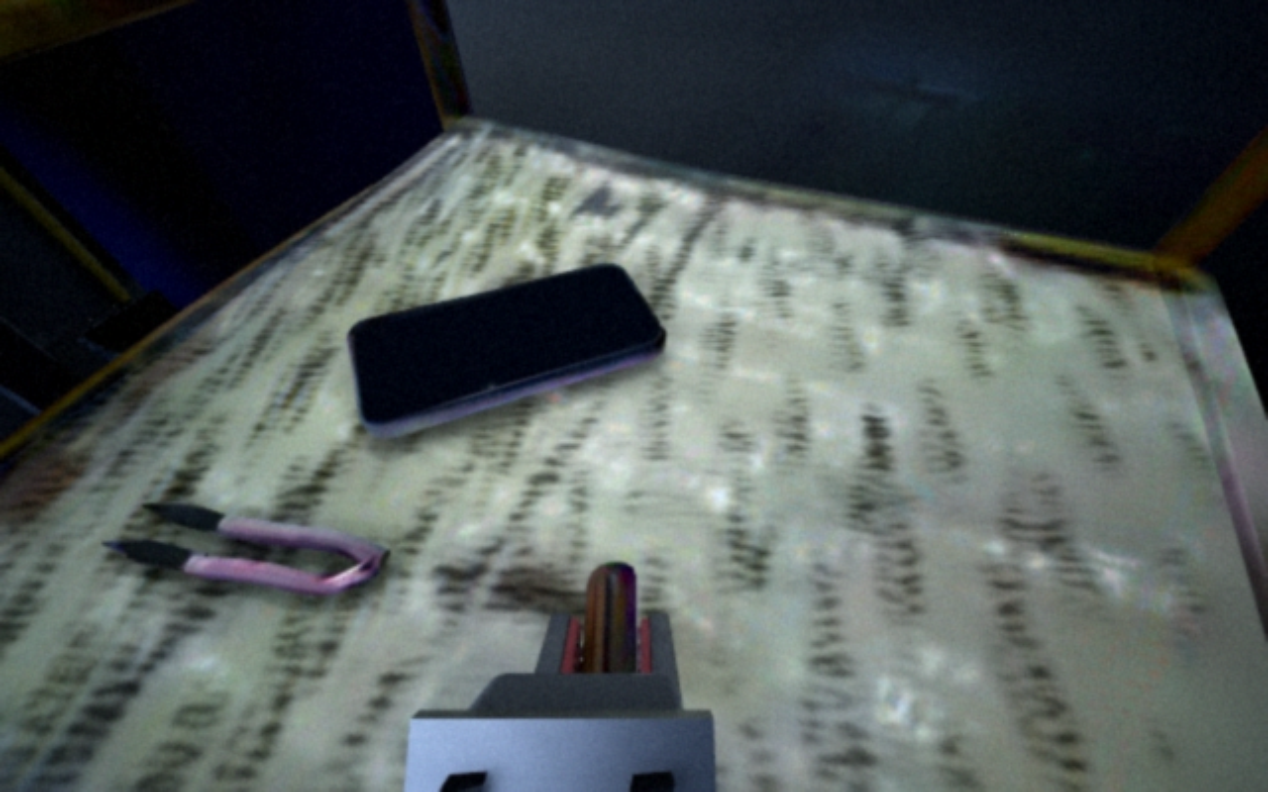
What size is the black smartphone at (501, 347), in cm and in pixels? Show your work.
Physical size ~ 14.0 cm
Opposite edges: (355, 384), (651, 310)
Apparent size = sqrt((651 - 355)**2 + (384 - 310)**2) = 305 px
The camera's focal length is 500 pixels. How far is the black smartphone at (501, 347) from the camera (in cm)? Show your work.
Depth = focal length * physical size / apparent size = 500 * 14.0 / 305 = 23.0 cm
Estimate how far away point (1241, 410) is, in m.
0.227
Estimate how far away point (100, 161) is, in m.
0.426
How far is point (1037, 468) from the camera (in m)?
0.209
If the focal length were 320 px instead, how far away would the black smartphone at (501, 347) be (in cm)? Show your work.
Depth = focal length * physical size / apparent size = 320 * 14.0 / 305 = 14.7 cm
